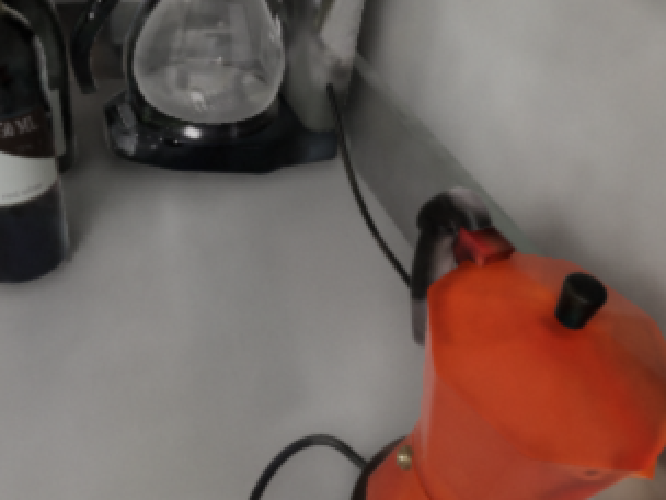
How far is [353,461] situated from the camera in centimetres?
45.8

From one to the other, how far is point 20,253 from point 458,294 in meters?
0.371

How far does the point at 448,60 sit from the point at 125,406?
370 mm

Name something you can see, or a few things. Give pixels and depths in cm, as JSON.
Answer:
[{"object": "red moka pot", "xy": [548, 384], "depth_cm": 24.5}, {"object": "glass coffee carafe", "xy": [196, 47], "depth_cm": 58.6}]

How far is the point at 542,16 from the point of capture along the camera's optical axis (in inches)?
16.92

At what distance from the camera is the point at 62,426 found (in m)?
0.453

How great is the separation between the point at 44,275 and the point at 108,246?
57 mm

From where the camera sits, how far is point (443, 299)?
0.279 meters

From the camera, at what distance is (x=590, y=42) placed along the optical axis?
39.8cm

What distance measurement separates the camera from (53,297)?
52.6 centimetres

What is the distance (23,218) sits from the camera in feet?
1.590

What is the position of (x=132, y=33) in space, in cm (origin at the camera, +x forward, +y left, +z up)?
(58.2, 18.5, 20.3)

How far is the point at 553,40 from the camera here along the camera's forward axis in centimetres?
42.6

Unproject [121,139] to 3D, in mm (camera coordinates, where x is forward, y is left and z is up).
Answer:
(633, 208, 113)
